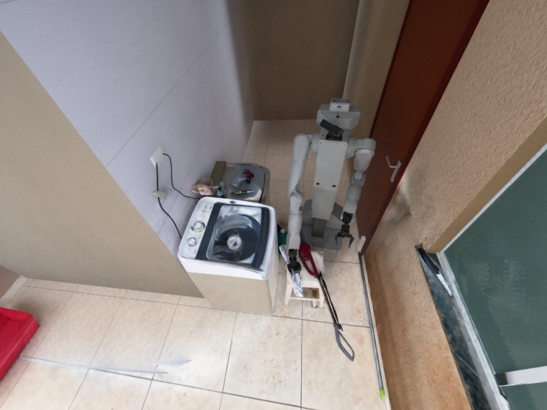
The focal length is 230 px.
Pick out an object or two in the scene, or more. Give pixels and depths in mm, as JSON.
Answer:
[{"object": "grey mop pole", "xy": [381, 392], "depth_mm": 1813}, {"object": "washing machine", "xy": [262, 287], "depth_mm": 1691}]

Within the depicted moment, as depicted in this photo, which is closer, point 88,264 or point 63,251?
point 63,251

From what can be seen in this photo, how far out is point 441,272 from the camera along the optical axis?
128.1 cm

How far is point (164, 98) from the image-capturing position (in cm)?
148.2

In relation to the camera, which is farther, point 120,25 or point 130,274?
point 130,274

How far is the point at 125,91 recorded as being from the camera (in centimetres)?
113.4

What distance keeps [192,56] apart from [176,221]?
1357 millimetres

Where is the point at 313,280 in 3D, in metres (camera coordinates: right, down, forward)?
(0.309, 0.626, 1.929)

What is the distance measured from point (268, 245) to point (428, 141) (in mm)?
1163

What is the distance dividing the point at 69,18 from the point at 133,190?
2.433 ft

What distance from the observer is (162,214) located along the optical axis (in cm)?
151.1

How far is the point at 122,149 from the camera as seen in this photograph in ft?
3.701

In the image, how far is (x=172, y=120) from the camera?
5.204 ft

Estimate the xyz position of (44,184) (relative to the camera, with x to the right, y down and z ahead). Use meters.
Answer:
(-1.251, -0.107, 1.157)

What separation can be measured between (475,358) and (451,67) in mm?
1330

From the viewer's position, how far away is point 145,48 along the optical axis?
1279 millimetres

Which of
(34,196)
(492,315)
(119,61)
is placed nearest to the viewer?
(492,315)

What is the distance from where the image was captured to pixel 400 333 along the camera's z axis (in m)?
1.632
